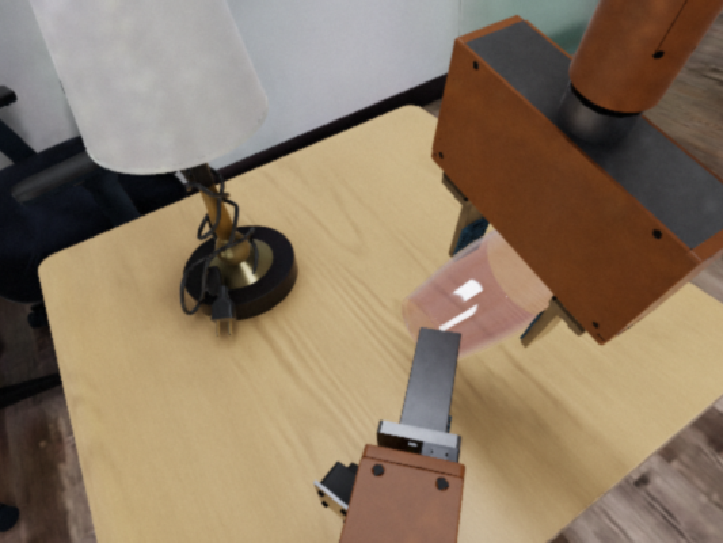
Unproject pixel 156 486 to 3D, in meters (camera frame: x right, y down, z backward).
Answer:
(-0.179, 0.188, -0.440)

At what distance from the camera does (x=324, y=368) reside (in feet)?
1.648

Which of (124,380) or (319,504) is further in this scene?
(124,380)

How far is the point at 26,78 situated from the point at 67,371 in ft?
4.103

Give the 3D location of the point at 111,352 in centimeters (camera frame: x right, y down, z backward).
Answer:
(-27.1, 8.8, -54.8)

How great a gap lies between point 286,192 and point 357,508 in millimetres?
561

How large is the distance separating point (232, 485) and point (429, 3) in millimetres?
1999

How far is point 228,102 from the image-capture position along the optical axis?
39.0cm

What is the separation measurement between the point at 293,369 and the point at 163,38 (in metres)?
0.312

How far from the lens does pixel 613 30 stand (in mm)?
180

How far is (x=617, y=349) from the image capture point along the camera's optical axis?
1.569 feet

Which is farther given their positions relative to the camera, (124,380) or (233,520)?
(124,380)

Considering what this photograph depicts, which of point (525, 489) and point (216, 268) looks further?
point (216, 268)

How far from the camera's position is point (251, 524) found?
0.409m

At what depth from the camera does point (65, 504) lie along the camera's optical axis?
46.80 inches

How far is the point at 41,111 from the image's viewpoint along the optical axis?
4.846 ft

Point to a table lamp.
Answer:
(151, 94)

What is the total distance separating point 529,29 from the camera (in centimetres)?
26.1
